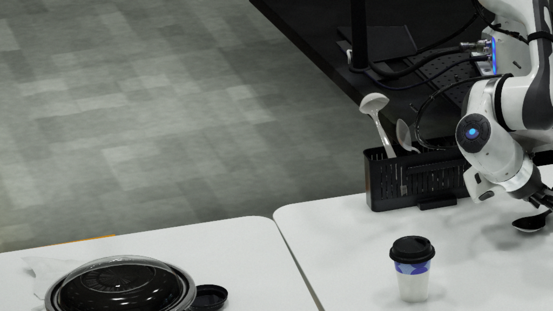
The Euclidean distance from the spot at pixel (16, 256) to the black spoon @ (521, 223) measures 0.96 meters.
The Euclidean distance from the spot at pixel (331, 231) to the spot at pixel (437, 27) measures 0.98 meters.
The Euclidean distance from the spot at pixel (542, 163) to the spot at pixel (260, 4) measures 0.97 meters.
The Euclidean distance from the spot at pixel (261, 252) to the spot at pixel (132, 249) measures 0.25 meters.
Subtracting the depth of the black spoon @ (521, 223) from that of the spot at pixel (437, 27) gives 0.87 meters.
The distance from the camera to the spot at pixel (261, 252) is 4.18 meters.
